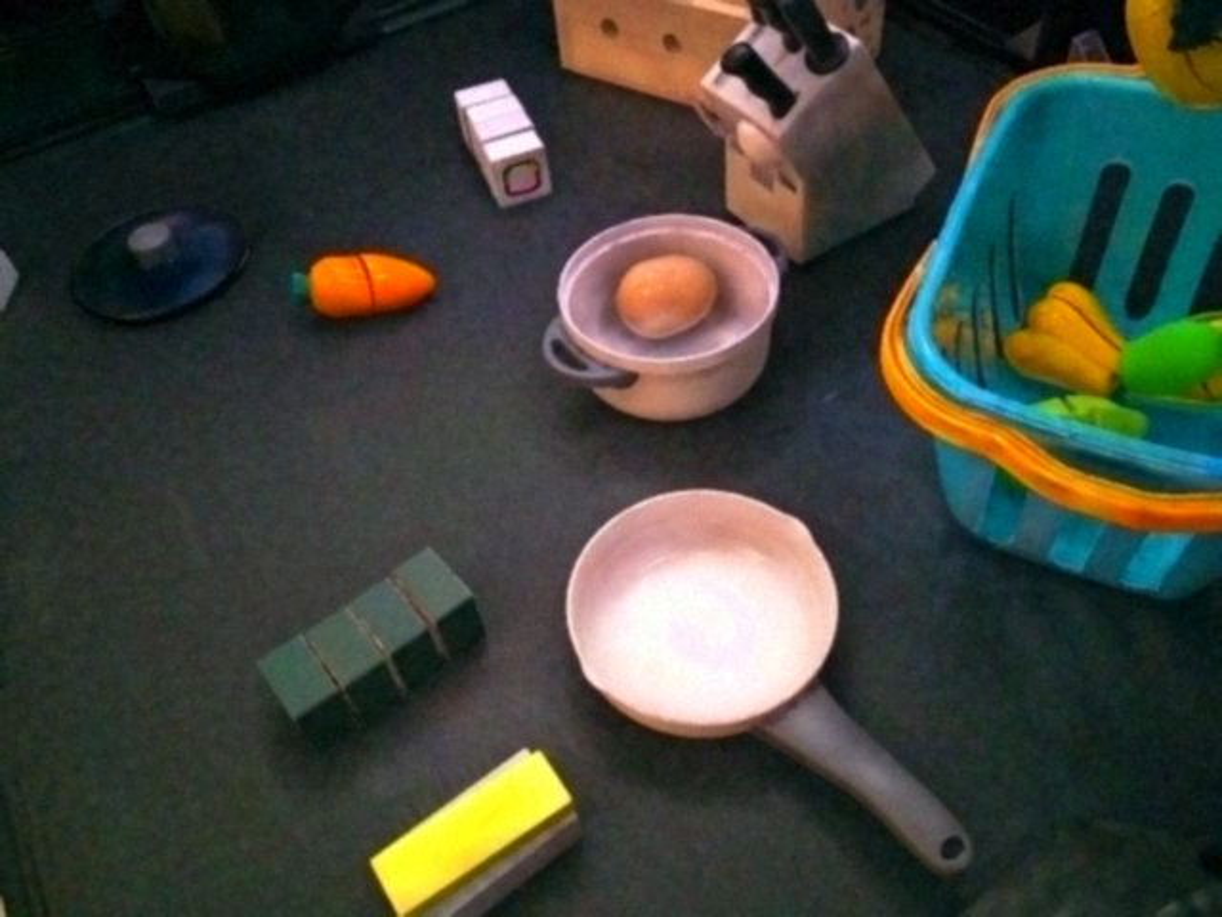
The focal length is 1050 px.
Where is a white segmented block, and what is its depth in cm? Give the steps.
Location: (510, 155)
Edges: (509, 137), (527, 200)
Span in pixels = √((527 − 509)² + (200 − 137)²) = 66 px
Real span ≈ 4.1 cm
Depth = focal length × real span / span in pixels = 1050 × 4.1 / 66 = 65.2 cm
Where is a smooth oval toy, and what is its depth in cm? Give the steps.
Location: (661, 298)
Edges: (618, 311), (714, 279)
Span in pixels = √((714 − 618)² + (311 − 279)²) = 101 px
Real span ≈ 5.6 cm
Depth = focal length × real span / span in pixels = 1050 × 5.6 / 101 = 58.2 cm
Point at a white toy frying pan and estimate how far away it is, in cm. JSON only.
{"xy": [749, 581], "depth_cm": 48.9}
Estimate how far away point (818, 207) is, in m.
0.601
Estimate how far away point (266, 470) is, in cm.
56.7
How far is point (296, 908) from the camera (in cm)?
41.7
